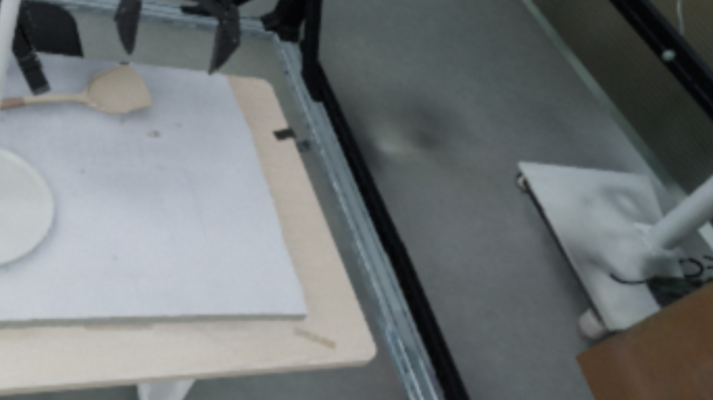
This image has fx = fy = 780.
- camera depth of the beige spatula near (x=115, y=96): 4.0 feet
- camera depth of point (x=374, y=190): 7.7 feet
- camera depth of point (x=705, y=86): 4.6 feet
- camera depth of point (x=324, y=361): 3.7 feet
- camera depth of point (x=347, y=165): 7.8 feet
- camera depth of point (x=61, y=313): 3.1 feet
